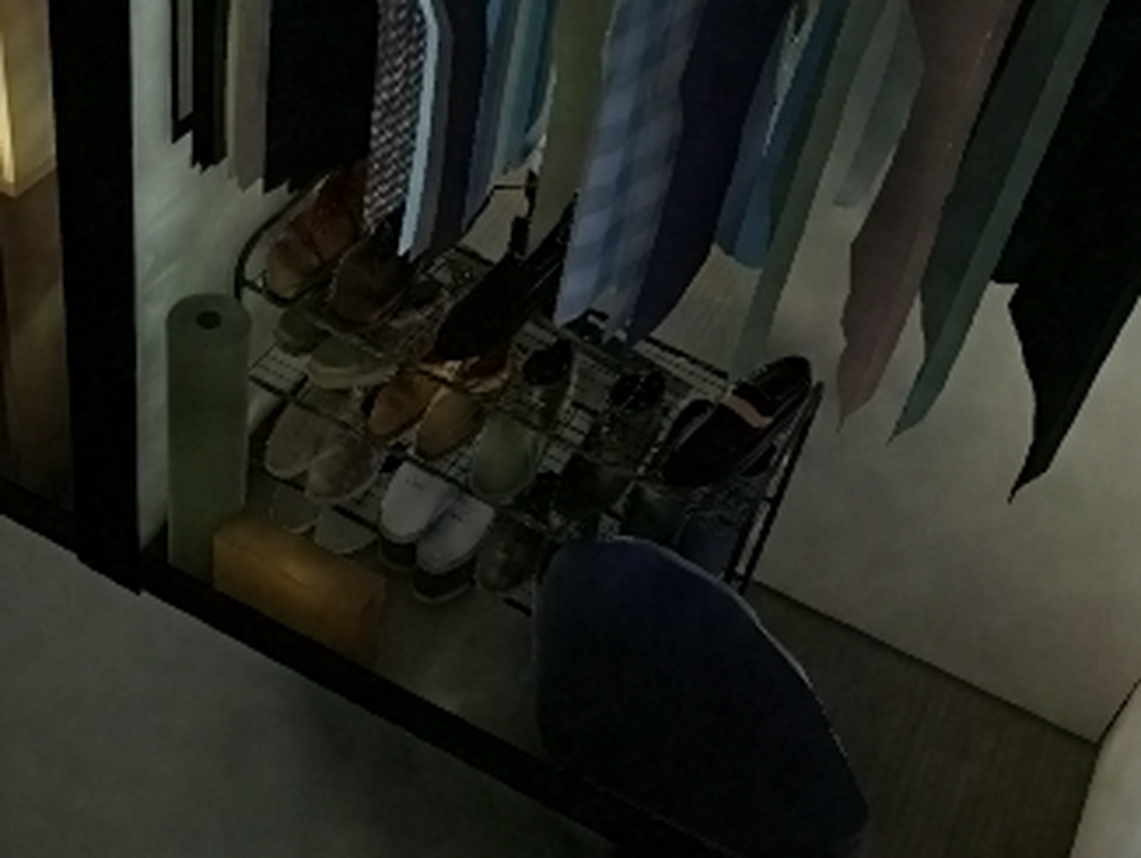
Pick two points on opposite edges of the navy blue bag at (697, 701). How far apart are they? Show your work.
Real size ≈ 50.8 cm
Edge pixels: (532, 618), (853, 779)
Size in the image = √((853 − 532)² + (779 − 618)²) = 359 px
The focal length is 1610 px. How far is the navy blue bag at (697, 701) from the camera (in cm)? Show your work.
Distance from the camera = focal length × real size ÷ size in the image = 1610 × 50.8 ÷ 359 = 227.8 cm
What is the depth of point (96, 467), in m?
2.627
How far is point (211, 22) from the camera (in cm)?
206.7
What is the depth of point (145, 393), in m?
2.485
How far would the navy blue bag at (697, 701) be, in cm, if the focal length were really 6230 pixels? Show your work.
Distance from the camera = focal length × real size ÷ size in the image = 6230 × 50.8 ÷ 359 = 881.6 cm
